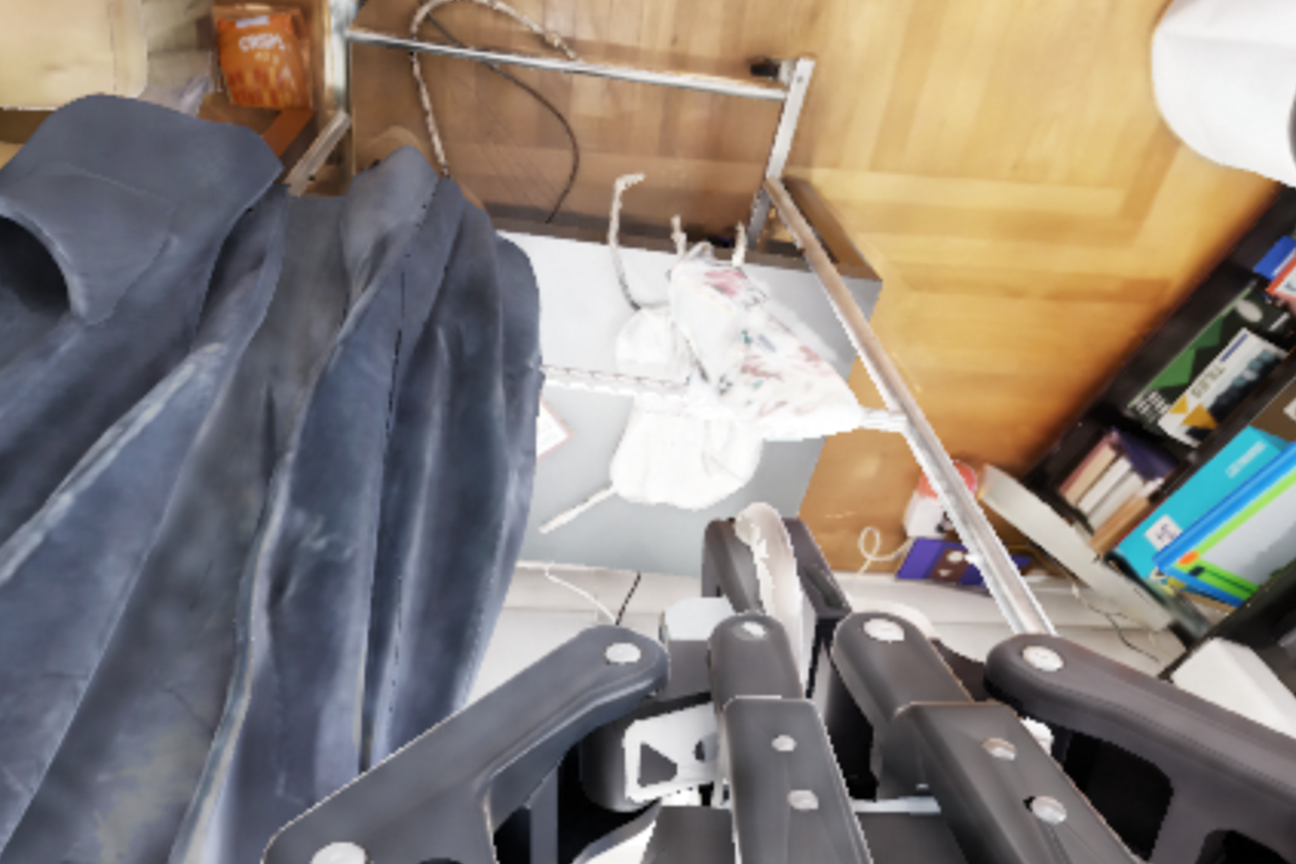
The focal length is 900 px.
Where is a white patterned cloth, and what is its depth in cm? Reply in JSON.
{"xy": [785, 402], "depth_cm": 86.4}
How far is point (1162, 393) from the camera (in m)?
1.746
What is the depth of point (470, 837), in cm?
8.9
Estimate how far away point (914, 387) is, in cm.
183.8
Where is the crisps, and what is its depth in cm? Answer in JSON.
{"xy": [277, 68], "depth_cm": 145.1}
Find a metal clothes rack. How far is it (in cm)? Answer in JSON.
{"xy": [991, 559], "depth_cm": 71.2}
